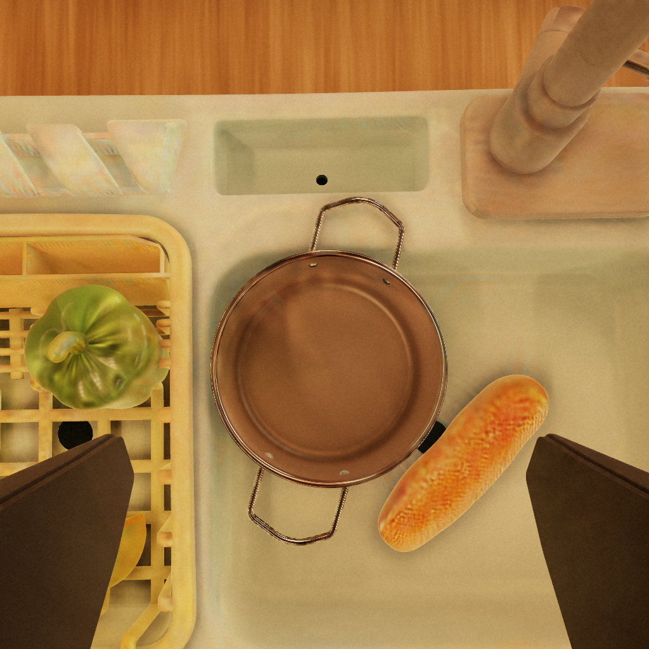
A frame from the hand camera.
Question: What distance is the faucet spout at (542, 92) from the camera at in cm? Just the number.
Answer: 24.5

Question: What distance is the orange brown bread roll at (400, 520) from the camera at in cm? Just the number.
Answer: 32.9

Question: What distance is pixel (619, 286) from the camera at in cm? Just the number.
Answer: 35.4

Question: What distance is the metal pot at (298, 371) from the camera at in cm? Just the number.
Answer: 35.8

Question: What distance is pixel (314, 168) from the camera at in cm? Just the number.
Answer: 34.9

